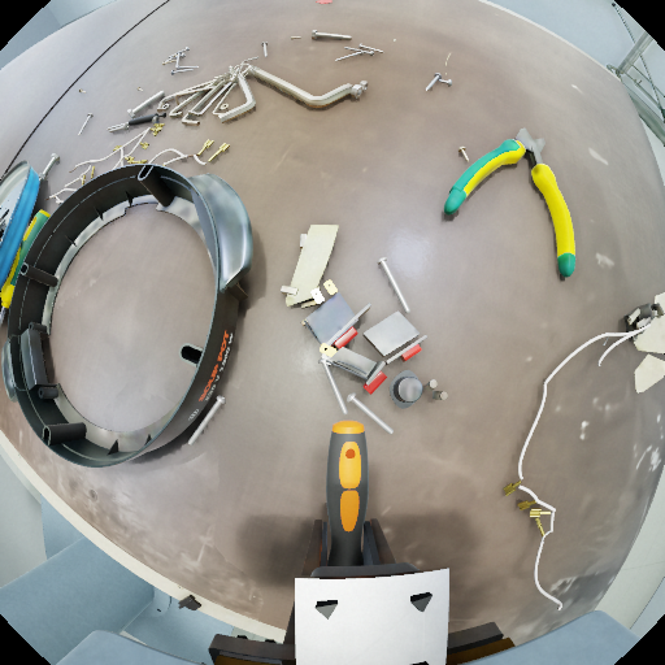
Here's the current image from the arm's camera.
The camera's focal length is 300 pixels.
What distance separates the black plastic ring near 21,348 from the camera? about 16.0 cm
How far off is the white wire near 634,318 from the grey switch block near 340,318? about 25.8 cm
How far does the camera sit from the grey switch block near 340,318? about 17.3 cm
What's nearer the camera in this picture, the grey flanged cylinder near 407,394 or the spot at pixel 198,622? the grey flanged cylinder near 407,394
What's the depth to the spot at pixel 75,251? about 20.1 cm
